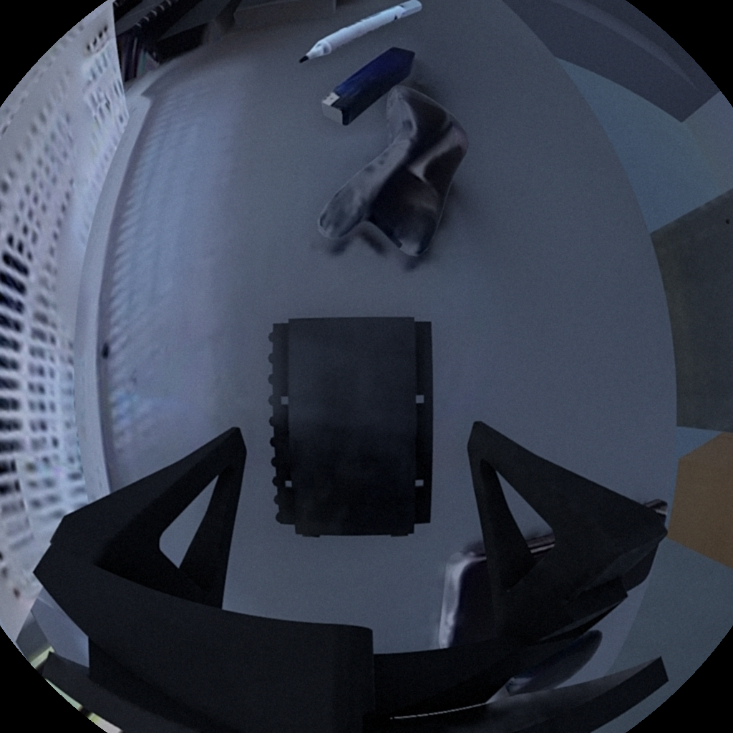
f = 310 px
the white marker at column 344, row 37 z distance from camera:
13cm.
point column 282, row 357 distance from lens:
13cm.
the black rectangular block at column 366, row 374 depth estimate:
12cm.
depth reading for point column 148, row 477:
7cm.
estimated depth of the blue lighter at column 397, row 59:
13cm.
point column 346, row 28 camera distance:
13cm.
